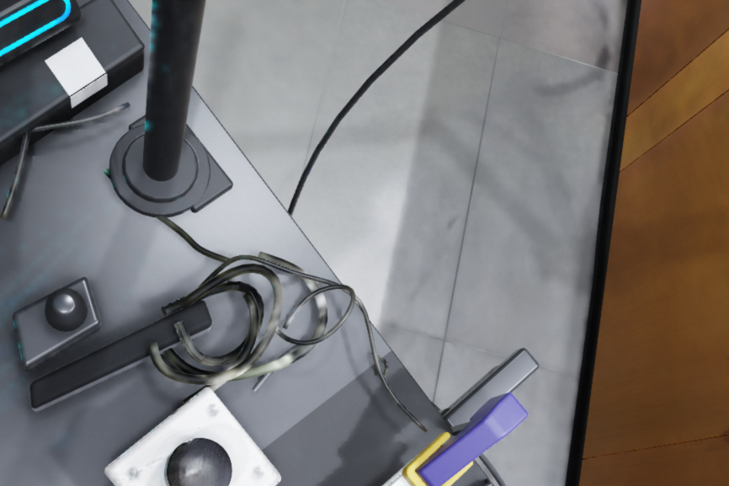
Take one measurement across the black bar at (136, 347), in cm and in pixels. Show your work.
Physical size ≈ 12.6 cm
Edges: (30, 398), (209, 313)
Size in pixels = √((209 - 30)² + (398 - 313)²) = 198 px
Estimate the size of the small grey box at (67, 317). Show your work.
Physical size ≈ 5.5 cm
Edges: (18, 343), (95, 303)
Size in pixels = √((95 - 18)² + (343 - 303)²) = 87 px
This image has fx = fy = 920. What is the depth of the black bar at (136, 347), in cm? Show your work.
Distance from the camera = focal length × physical size / size in pixels = 920 × 12.6 / 198 = 58.5 cm
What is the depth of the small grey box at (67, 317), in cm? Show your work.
Distance from the camera = focal length × physical size / size in pixels = 920 × 5.5 / 87 = 58.2 cm
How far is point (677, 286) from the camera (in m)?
1.30
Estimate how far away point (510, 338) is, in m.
1.58
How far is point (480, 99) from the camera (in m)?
1.70
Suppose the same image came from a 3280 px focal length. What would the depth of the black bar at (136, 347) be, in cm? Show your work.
Distance from the camera = focal length × physical size / size in pixels = 3280 × 12.6 / 198 = 208.7 cm
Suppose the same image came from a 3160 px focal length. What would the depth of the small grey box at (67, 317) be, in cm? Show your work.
Distance from the camera = focal length × physical size / size in pixels = 3160 × 5.5 / 87 = 199.8 cm
